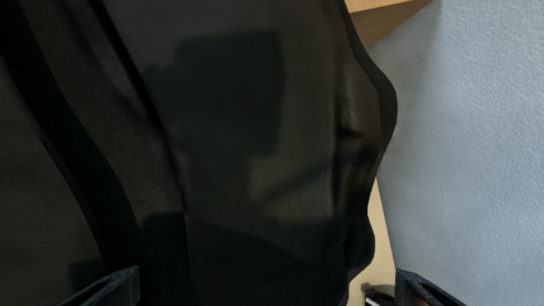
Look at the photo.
Operator: How far to the left or right of where the gripper is pointing is the surface at (96, 75)?
Robot: left 8.5 centimeters
Operator: How far to the left or right of where the gripper is pointing is the surface at (442, 224)?
Robot: right 23.2 centimeters
Operator: How far to the left or right of where the gripper is pointing is the surface at (536, 276)?
Robot: right 24.8 centimeters
Operator: From the camera's perspective on the wrist, up or down to point at the surface at (96, 75)?
Robot: up
Operator: depth of the surface at (536, 276)
Robot: 18.5 centimeters
